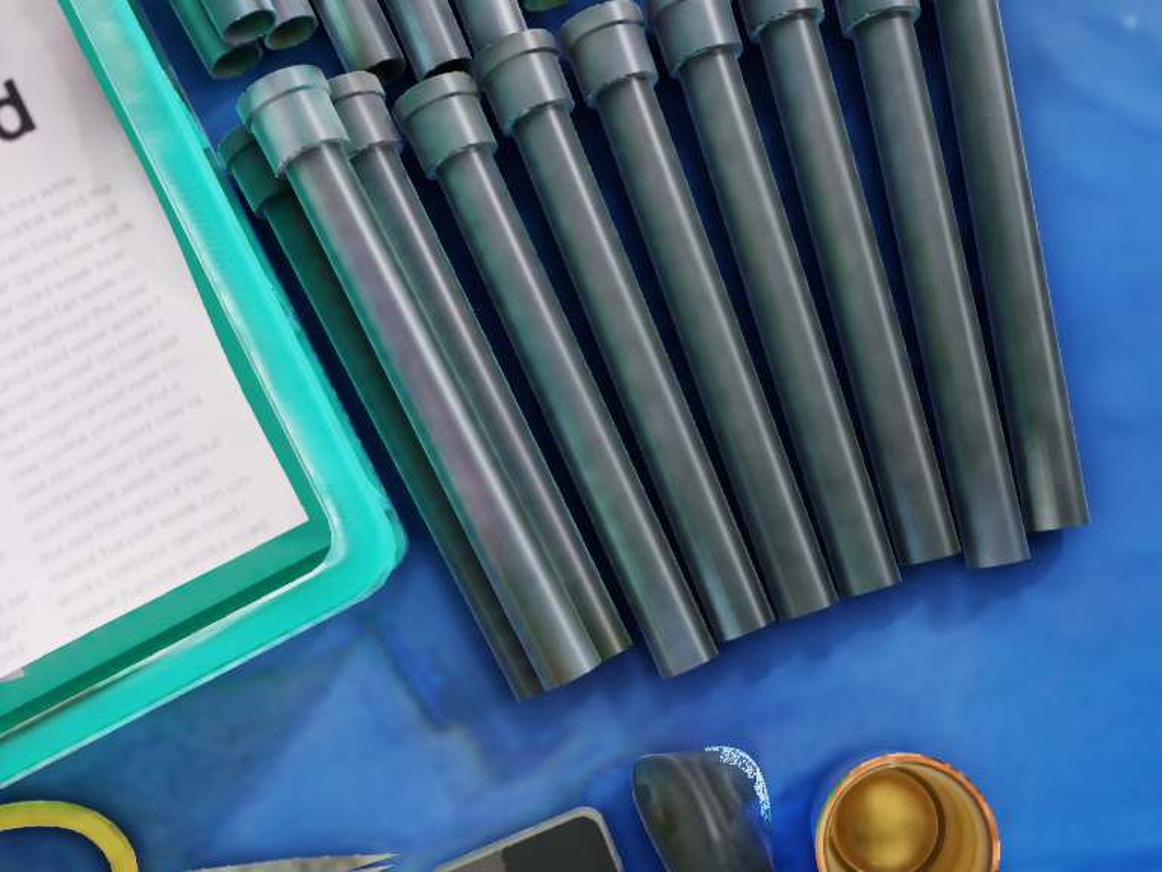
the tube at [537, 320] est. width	0.9 inches.
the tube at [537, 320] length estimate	8.6 inches.
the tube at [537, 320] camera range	19.7 inches.
